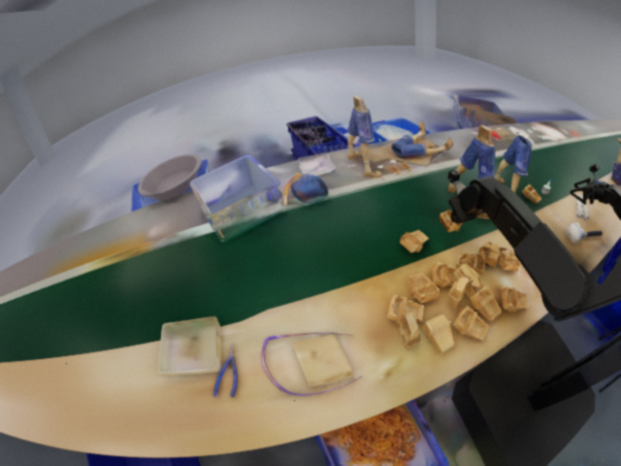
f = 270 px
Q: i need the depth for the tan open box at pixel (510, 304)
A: 55.2 centimeters
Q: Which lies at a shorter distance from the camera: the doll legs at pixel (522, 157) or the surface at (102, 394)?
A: the surface at (102, 394)
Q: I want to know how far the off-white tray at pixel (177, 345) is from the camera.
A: 62.9 centimeters
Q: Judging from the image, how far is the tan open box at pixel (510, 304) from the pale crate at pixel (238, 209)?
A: 85.3 centimeters
